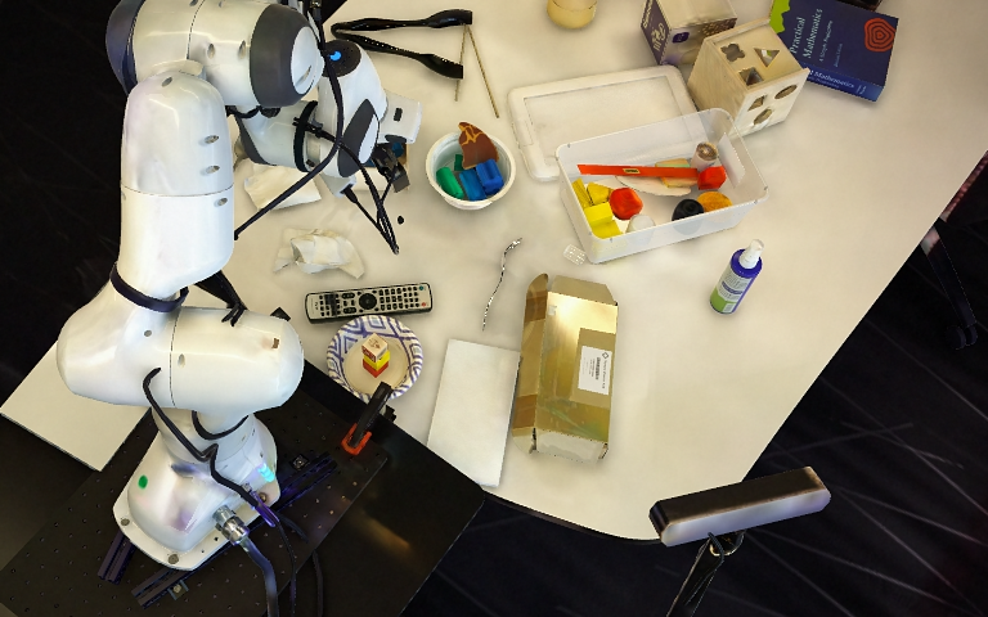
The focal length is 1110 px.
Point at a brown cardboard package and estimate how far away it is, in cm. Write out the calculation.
Pixel: (584, 324)
Edges: (519, 363), (613, 374)
Apparent size = sqrt((613 - 519)^2 + (374 - 363)^2) = 95 px
Physical size: about 14.9 cm
Distance from the camera = focal length * physical size / apparent size = 1110 * 14.9 / 95 = 174.1 cm
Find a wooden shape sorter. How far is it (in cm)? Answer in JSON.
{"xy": [786, 77], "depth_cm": 195.4}
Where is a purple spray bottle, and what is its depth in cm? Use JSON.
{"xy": [737, 287], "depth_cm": 179.9}
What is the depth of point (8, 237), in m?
2.68
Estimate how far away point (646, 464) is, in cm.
174.8
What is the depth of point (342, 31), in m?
2.10
